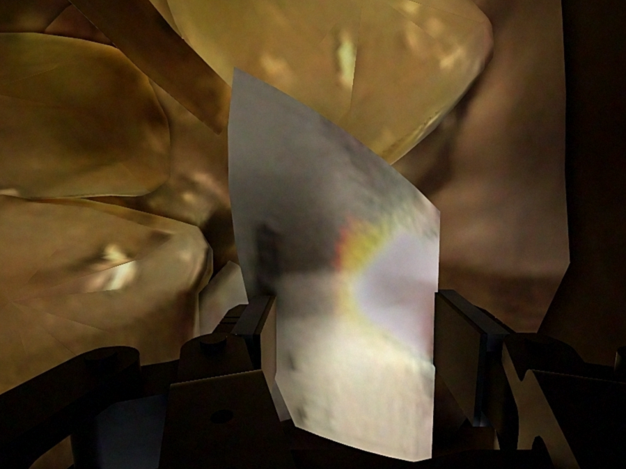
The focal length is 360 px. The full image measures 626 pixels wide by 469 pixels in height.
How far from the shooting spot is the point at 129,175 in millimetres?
221

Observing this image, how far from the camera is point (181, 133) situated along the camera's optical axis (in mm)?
234

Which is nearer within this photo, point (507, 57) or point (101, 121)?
point (507, 57)

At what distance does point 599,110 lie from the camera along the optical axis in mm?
172

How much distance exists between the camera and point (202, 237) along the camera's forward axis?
0.748 ft

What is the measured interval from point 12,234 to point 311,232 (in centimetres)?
19.1

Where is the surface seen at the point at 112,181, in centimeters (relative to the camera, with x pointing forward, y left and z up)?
(22.2, 12.3, 3.2)

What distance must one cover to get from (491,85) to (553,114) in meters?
0.036

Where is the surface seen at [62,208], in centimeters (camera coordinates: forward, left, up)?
(20.7, 14.3, 1.5)

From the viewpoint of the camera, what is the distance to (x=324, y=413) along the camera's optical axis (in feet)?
0.339

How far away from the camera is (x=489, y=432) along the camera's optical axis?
10.17 inches

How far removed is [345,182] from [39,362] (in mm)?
188

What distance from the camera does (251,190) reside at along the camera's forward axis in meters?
0.102

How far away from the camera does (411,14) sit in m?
0.161

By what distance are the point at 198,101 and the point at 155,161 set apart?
0.106 metres

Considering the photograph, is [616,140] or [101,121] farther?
[101,121]

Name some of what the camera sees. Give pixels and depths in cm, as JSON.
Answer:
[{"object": "small white paper label", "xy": [364, 387], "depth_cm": 10.4}]

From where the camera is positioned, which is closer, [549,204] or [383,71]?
[383,71]
